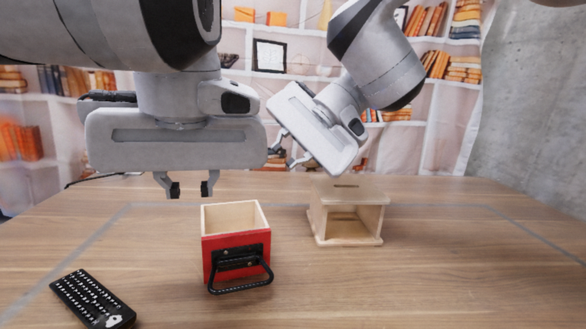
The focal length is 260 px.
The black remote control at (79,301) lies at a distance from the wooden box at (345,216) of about 53 cm.
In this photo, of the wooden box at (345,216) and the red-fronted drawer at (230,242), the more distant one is the wooden box.
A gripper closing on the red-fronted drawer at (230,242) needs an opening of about 11 cm.
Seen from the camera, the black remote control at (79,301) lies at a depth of 37 cm.
